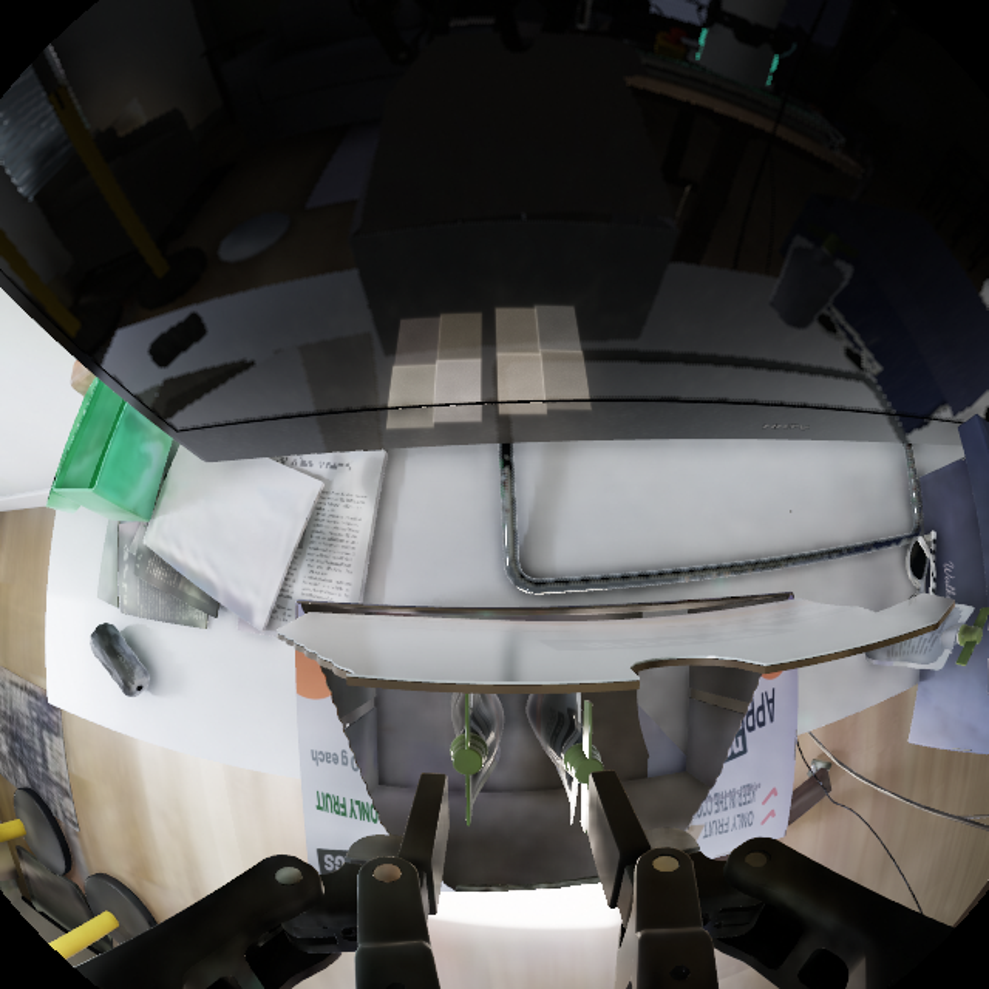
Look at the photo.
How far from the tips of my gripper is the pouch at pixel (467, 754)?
0.064 meters
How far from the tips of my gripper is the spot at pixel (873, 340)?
0.296 meters
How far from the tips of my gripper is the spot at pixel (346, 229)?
0.194 meters
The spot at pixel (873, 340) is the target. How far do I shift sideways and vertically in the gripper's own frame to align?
right: 0.222 meters and up: 0.184 meters
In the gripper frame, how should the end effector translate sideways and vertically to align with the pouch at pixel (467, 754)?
left: 0.018 meters and down: 0.019 meters
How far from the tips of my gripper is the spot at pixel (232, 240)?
0.212 meters
